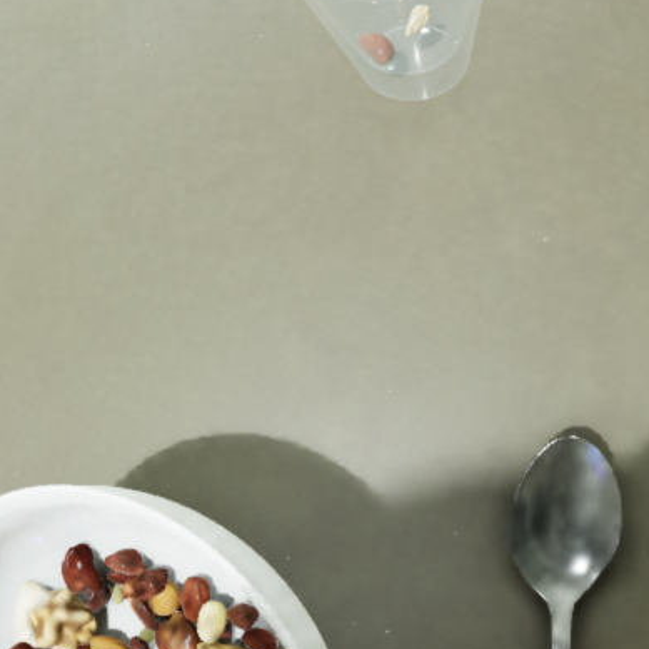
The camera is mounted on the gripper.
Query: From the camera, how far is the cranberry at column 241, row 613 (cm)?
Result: 18.6
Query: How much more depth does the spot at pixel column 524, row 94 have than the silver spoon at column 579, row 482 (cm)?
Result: 5.0
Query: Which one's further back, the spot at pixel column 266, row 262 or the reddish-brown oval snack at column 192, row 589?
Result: spot at pixel column 266, row 262
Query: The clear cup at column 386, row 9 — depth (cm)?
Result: 18.7
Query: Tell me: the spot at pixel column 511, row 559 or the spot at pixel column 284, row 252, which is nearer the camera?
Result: spot at pixel column 511, row 559
